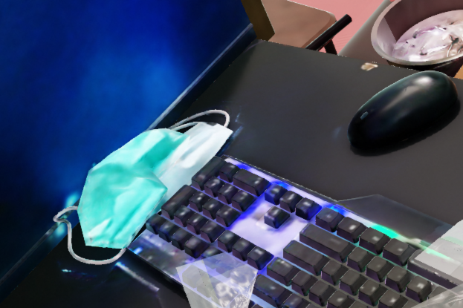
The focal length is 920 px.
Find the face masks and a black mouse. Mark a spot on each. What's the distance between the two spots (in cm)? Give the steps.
Face masks: pixel (128, 185), depth ≈ 84.4 cm
Black mouse: pixel (402, 122), depth ≈ 77.2 cm
Gap in the image plane ≈ 24.2 cm
Depth gap = 84.4 - 77.2 = 7.2 cm
Straight-line distance = √(gap in the image plane² + depth gap²) = √(24.2² + 7.2²) = 25.2 cm
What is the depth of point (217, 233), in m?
0.776
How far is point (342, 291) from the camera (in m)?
0.684
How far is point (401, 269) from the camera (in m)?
0.662
